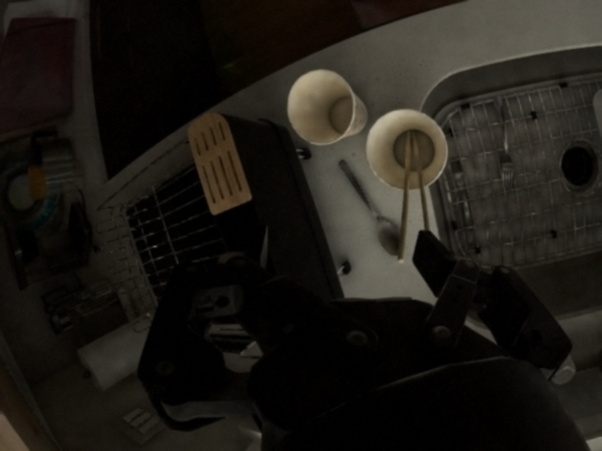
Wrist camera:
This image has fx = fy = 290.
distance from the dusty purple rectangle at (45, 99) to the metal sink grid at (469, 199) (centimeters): 136.0
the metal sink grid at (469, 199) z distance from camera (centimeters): 54.0
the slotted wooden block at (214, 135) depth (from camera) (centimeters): 29.6
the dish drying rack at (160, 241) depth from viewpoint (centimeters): 60.9
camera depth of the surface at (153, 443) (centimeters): 48.4
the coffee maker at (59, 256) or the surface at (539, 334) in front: surface at (539, 334)
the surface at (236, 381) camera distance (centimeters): 7.1
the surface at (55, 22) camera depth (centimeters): 66.8
